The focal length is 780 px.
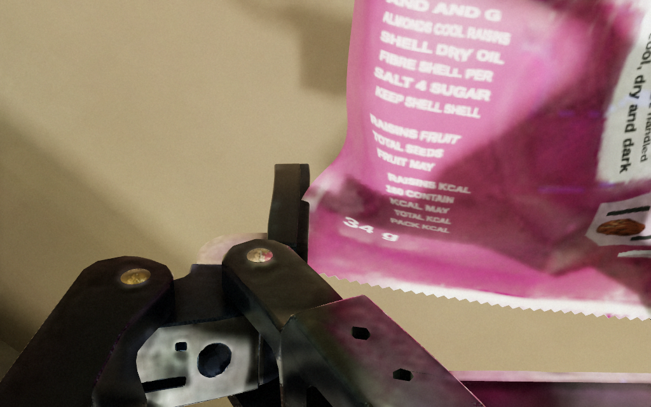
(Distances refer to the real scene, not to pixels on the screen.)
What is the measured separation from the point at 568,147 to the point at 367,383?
56 mm

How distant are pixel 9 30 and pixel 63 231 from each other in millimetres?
104

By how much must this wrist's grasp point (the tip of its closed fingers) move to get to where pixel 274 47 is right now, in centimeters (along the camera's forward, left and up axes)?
(10.8, 4.7, 5.4)

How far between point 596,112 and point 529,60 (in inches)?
0.65

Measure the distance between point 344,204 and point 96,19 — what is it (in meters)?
0.191

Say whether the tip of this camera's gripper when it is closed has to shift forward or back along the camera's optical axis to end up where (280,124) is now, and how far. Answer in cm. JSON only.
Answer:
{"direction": "forward", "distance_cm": 12.8}

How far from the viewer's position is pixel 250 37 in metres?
0.279

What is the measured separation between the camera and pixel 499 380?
0.320 feet

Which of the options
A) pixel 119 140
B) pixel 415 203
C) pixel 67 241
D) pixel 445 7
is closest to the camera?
pixel 445 7

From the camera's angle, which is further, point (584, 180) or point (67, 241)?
point (67, 241)

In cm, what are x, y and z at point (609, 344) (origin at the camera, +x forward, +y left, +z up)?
(32.6, -11.9, -5.9)

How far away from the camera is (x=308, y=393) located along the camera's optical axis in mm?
97

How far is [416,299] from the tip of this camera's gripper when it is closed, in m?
0.173

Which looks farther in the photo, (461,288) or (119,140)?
(119,140)

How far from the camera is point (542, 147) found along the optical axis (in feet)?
0.391

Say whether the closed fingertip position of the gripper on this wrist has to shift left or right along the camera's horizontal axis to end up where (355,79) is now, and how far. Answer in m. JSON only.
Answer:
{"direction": "left", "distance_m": 0.024}

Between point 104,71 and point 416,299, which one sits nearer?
point 104,71

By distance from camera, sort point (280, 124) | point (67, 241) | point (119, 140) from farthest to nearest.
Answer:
point (67, 241), point (119, 140), point (280, 124)

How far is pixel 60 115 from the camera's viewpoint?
0.325 m

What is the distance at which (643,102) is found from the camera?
0.120m

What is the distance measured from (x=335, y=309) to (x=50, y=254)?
316 millimetres

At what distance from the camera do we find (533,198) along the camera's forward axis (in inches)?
4.87

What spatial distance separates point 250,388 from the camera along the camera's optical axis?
12.3 centimetres

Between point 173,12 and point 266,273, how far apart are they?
19.0 cm

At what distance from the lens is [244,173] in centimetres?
31.9

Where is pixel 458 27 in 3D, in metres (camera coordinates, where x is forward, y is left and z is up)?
(0.108, -0.018, 0.024)

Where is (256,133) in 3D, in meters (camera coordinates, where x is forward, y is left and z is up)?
(0.305, 0.027, 0.027)
